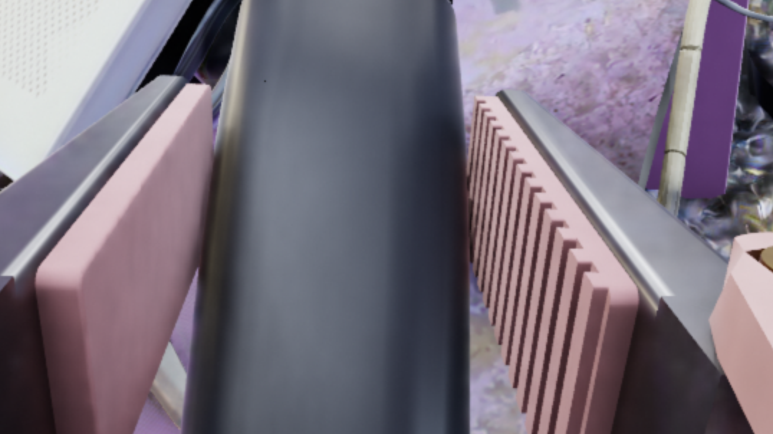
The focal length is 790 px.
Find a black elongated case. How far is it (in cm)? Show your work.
Pixel: (321, 142)
Opposite edges: (198, 269), (469, 279)
Size in pixels = sqrt((469 - 198)**2 + (279 - 269)**2) = 271 px
Real size ~ 3.2 cm
Depth = focal length * real size / size in pixels = 790 * 3.2 / 271 = 9.3 cm
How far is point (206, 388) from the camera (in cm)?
8.2
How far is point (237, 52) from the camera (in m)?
0.116
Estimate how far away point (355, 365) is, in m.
0.082
